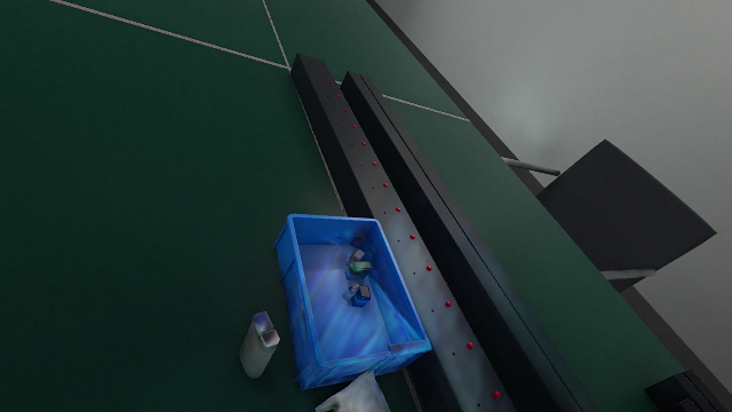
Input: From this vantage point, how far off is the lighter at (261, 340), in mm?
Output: 312 mm
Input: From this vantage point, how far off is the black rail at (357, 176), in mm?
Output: 566 mm
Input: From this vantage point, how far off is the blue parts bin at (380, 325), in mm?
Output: 444 mm
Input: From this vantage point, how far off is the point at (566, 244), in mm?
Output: 844 mm
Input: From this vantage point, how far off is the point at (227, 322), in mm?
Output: 371 mm
